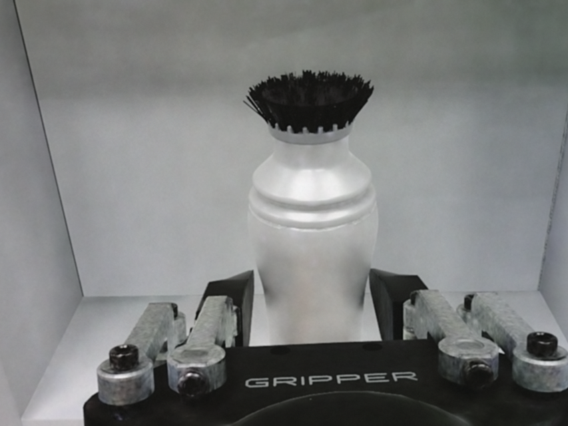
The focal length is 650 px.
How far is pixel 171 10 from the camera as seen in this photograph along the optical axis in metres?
0.297

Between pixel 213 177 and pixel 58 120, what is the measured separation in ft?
0.267

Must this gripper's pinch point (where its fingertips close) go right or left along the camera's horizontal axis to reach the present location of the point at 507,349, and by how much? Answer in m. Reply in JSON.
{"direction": "right", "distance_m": 0.035}

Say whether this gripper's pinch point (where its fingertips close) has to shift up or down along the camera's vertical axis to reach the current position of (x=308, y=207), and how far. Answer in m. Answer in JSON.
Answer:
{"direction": "up", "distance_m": 0.024}

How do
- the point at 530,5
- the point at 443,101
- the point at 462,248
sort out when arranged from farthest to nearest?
the point at 462,248, the point at 443,101, the point at 530,5

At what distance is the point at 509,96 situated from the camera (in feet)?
1.013

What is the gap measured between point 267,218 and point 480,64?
0.165m

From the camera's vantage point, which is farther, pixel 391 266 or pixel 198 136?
pixel 391 266

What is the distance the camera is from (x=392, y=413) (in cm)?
9.0

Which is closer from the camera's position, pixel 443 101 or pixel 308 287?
pixel 308 287

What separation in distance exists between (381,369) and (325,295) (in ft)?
0.204

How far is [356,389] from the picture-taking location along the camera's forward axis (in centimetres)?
12.5

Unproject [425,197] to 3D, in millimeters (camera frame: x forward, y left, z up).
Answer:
(336, -74, 8)

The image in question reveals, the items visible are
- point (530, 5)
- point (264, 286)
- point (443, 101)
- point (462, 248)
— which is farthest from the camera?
point (462, 248)

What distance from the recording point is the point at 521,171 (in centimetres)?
32.7

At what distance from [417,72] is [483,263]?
11.6 cm

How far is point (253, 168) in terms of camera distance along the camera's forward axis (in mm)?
332

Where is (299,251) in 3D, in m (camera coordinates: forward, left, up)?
(0.188, -0.004, -0.011)

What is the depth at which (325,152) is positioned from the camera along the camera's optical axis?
184 millimetres

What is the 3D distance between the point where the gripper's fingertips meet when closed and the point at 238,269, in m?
0.132

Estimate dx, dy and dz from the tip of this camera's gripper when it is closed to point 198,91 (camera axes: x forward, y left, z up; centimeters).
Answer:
(7.9, 5.2, 8.1)

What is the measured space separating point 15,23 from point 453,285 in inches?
10.26

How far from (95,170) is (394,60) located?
0.528 feet

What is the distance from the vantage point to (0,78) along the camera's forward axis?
0.933ft

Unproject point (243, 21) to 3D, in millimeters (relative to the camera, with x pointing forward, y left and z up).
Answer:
(297, 19, 88)

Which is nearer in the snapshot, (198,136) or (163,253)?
(198,136)

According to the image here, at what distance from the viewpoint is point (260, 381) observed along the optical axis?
13.0 centimetres
